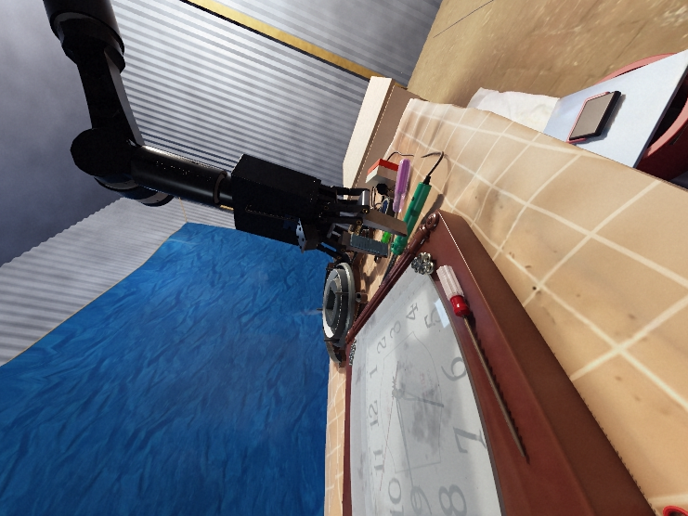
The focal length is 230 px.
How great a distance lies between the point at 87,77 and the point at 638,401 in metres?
0.568

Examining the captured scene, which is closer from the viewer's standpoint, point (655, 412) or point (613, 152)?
point (655, 412)

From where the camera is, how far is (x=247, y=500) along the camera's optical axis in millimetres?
1117

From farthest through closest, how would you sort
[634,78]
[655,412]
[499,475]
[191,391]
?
[191,391] → [634,78] → [499,475] → [655,412]

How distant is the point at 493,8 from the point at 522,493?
207.2 centimetres

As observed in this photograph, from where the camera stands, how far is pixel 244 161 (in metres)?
0.253

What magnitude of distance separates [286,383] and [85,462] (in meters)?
1.018

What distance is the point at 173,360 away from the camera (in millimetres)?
1617

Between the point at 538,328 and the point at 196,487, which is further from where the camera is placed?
the point at 196,487

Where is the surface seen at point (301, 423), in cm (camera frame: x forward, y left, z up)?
(129.3, 24.1, -92.2)

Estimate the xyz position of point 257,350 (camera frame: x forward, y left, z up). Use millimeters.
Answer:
(1753, 661, -699)

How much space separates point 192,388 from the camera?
150.0 cm

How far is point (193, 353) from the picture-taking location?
1679 mm

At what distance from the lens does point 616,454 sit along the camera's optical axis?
114 mm

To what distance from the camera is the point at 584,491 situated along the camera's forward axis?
3.82 inches

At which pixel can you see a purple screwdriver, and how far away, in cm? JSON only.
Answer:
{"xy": [399, 203], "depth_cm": 42.7}

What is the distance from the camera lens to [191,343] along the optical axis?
1732 millimetres

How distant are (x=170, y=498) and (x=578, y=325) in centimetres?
178.9

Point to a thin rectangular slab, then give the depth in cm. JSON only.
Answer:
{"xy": [599, 105], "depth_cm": 48.7}
